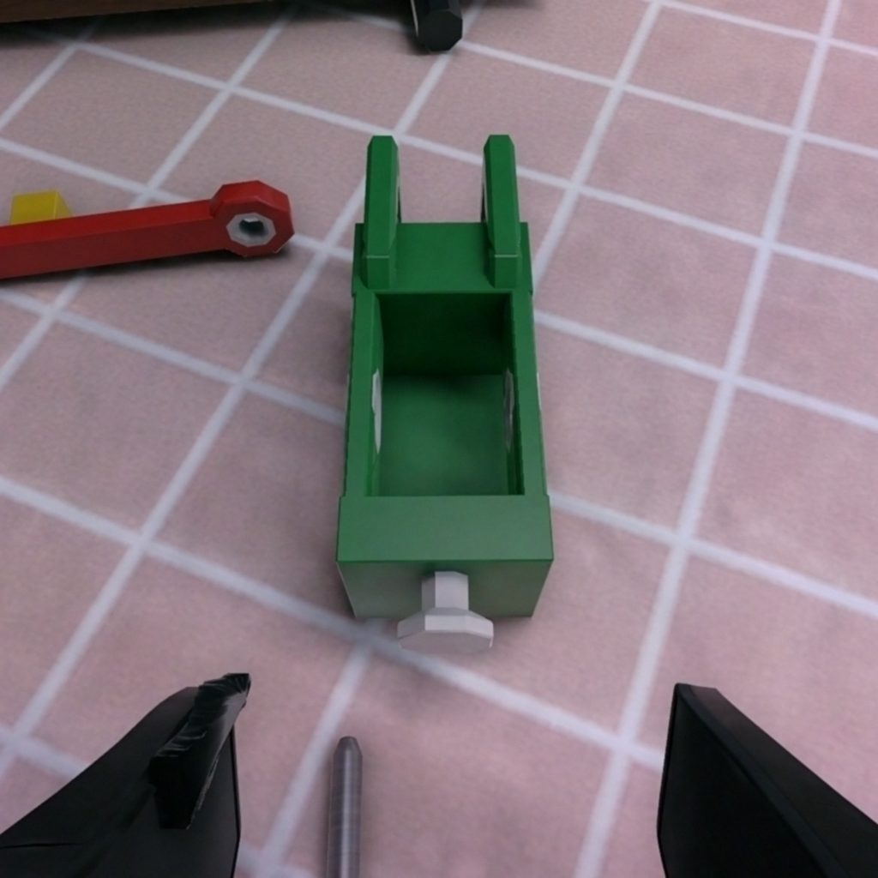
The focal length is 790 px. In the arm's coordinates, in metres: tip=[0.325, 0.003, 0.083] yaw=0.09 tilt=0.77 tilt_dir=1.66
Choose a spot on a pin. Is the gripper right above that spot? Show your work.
Pin: pixel (349, 856)
Where the gripper would land: (441, 781)
Gap right in the picture: about -0.014 m
Gap up in the picture: about -0.011 m
Picture right, in the arm's axes = (cos(yaw), sin(yaw)) = (cos(0.09), sin(0.09)) = (0.996, 0.090)
Picture up, in the arm's axes = (-sin(yaw), cos(yaw)) = (-0.090, 0.996)
Move = gap right * picture right + gap up * picture up = -0.014 * (0.996, 0.090) + (-0.011) * (-0.090, 0.996) = (-0.013, -0.012) m
New position = tip + move = (0.325, 0.003) + (-0.013, -0.012) = (0.312, -0.009) m
Length of the move = sqrt((-0.013)^2 + (-0.012)^2) = 0.018 m
Lined up (within 0.02 m)? 0.018 < 0.02, so yes
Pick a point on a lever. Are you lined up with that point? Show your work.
Lever: pixel (43, 217)
Where the gripper would land: (441, 781)
Gap right in the picture: about -0.088 m
Gap up in the picture: about 0.115 m
Picture right, in the arm's axes = (cos(yaw), sin(yaw)) = (cos(0.09), sin(0.09)) = (0.996, 0.090)
Picture up, in the arm's axes = (-sin(yaw), cos(yaw)) = (-0.090, 0.996)
Move = gap right * picture right + gap up * picture up = -0.088 * (0.996, 0.090) + 0.115 * (-0.090, 0.996) = (-0.098, 0.107) m
New position = tip + move = (0.325, 0.003) + (-0.098, 0.107) = (0.227, 0.110) m
Length of the move = sqrt((-0.098)^2 + 0.107^2) = 0.145 m
Lined up (within 0.02 m)? 0.145 >= 0.02, so no
